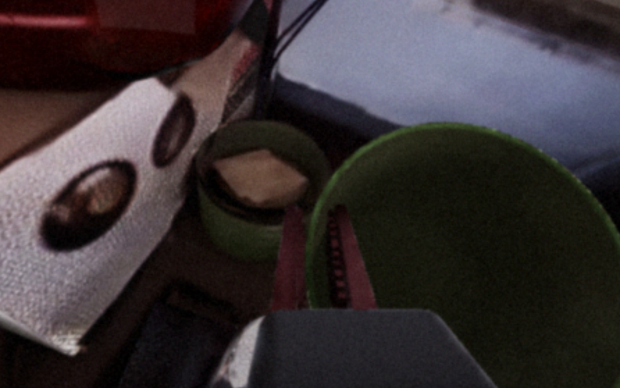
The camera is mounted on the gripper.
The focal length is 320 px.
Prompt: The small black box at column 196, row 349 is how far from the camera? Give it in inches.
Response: 8.1 in

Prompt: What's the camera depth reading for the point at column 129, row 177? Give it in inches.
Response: 7.1 in

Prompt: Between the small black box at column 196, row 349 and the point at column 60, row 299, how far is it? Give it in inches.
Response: 3.3 in

